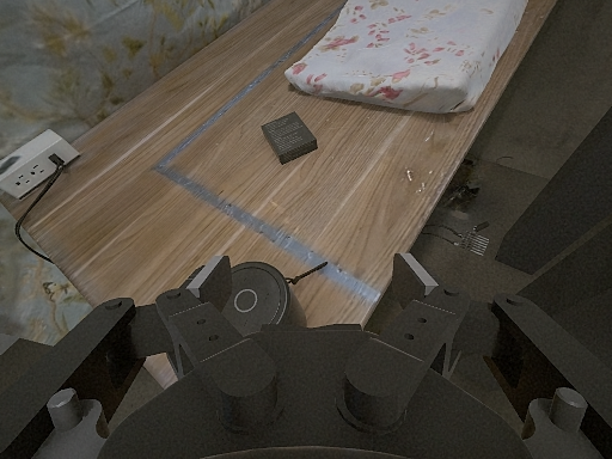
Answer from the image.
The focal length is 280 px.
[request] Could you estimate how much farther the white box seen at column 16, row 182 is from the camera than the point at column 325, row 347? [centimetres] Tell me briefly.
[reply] By about 45.3 cm.
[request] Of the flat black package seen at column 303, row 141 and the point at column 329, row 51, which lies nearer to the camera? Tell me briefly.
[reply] It's the flat black package seen at column 303, row 141.
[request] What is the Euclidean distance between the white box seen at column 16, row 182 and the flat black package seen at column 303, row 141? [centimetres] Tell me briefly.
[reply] Around 54.9 cm.
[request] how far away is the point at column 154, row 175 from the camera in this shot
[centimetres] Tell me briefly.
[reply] I'd say 52.0 cm.
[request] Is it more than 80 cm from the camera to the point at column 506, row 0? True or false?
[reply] False.
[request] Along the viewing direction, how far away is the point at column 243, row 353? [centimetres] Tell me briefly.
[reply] Somewhere near 6.3 cm.
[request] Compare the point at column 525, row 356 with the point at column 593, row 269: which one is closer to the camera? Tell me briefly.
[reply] It's the point at column 525, row 356.
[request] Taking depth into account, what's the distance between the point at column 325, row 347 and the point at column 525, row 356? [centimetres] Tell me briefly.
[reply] Around 5.6 cm.
